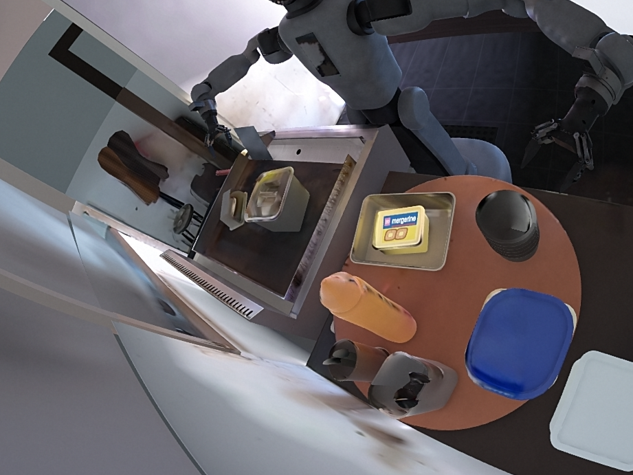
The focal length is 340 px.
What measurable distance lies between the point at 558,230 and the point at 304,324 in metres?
0.650

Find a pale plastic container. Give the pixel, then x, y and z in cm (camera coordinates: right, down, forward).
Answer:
(611, 403), at (43.9, 25.0, 32.2)

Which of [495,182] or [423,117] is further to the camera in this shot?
[423,117]

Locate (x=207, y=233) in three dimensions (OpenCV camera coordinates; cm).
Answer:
(-41.5, -1.5, 123.9)

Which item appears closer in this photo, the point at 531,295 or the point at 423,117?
the point at 531,295

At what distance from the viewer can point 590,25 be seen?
0.395 meters

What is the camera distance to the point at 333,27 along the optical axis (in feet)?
2.376

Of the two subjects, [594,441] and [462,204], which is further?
[462,204]

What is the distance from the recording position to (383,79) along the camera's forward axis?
0.897m

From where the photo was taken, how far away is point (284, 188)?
897 millimetres

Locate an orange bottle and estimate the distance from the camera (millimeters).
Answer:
[381,317], 596 millimeters

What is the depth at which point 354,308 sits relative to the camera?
0.545 metres

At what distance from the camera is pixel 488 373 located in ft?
1.408

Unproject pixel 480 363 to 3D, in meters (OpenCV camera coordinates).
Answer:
(0.247, 0.190, 0.443)

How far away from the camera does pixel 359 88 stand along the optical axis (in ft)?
2.967

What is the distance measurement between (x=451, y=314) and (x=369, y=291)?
243mm

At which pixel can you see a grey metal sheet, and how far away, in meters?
(258, 146), 1.191 meters

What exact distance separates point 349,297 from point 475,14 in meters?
0.721

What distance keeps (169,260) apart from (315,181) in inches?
22.50

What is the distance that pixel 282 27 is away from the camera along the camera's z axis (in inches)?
31.59
